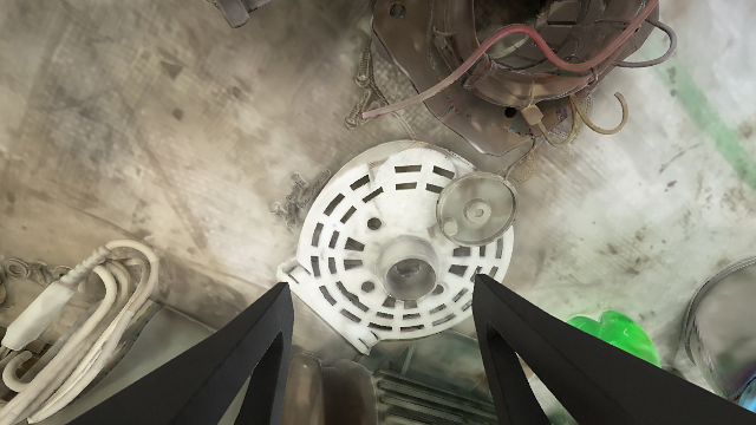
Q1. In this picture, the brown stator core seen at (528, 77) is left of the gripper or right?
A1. Right.

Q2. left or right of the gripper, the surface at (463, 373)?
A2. Right.

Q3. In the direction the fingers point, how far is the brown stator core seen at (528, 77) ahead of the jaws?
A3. 4.2 centimetres.

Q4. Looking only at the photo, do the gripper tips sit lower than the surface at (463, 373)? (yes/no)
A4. No.

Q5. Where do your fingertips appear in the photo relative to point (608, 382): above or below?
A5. Above.

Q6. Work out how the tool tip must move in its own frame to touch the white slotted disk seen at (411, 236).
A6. Right 2.0 centimetres; down 3.7 centimetres; forward 8.8 centimetres.

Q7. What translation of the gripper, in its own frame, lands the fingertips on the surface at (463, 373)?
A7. Right 6.7 centimetres; down 16.8 centimetres; forward 9.7 centimetres.

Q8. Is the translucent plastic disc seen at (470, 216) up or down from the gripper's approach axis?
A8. Down.

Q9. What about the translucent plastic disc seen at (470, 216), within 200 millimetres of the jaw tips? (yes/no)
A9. Yes.

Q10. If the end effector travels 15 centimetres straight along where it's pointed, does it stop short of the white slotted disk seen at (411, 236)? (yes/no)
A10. No.

